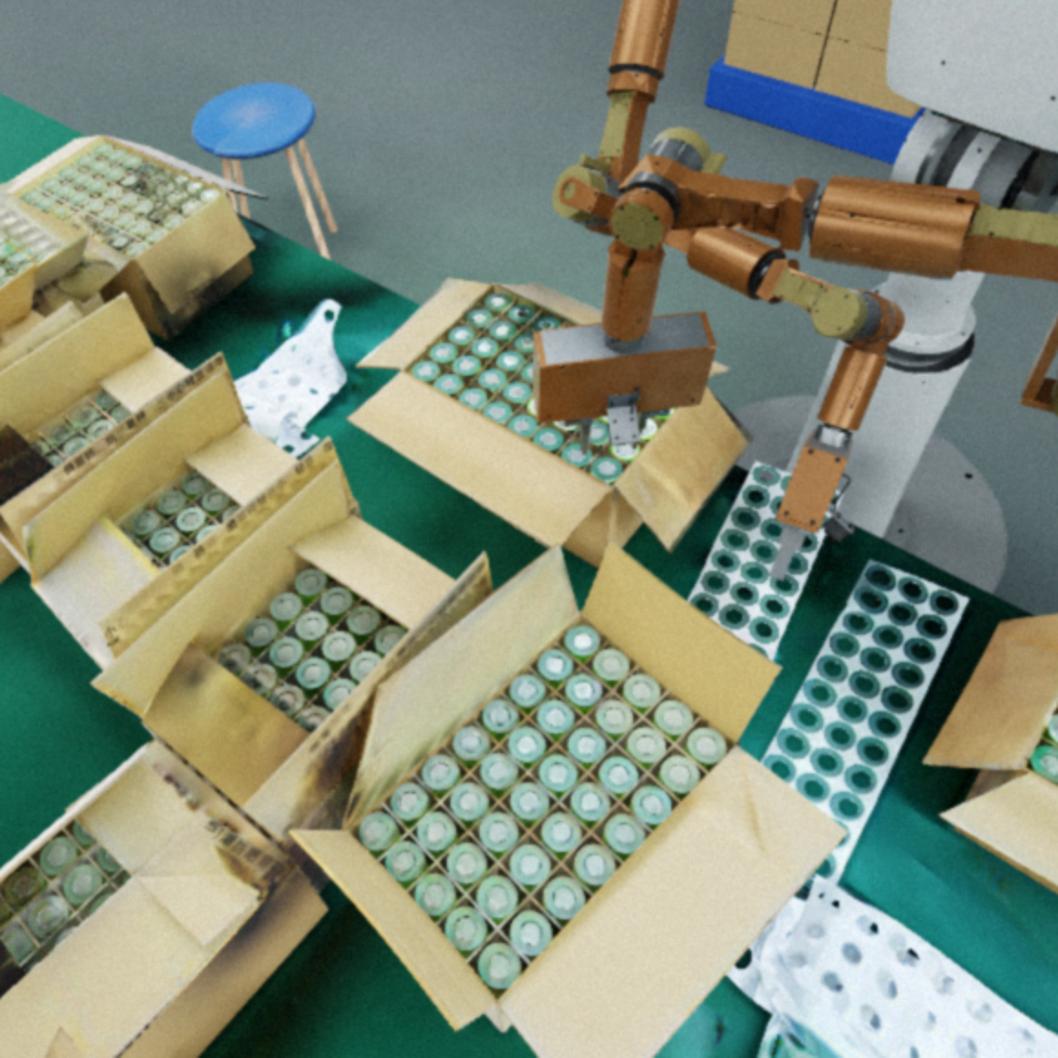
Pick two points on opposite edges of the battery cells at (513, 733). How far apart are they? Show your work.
True size: about 10.0 cm
Edge pixels: (510, 787), (517, 679)
Size in pixels = sqrt((517 - 510)^2 + (787 - 679)^2) = 108 px
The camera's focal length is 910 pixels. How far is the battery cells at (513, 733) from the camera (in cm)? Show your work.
Depth = focal length * true size / size in pixels = 910 * 10.0 / 108 = 84.3 cm
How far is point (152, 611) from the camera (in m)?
0.829
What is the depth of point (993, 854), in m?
0.846
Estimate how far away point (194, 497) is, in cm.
101.2
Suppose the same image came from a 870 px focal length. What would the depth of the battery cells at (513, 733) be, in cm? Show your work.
Depth = focal length * true size / size in pixels = 870 * 10.0 / 108 = 80.6 cm
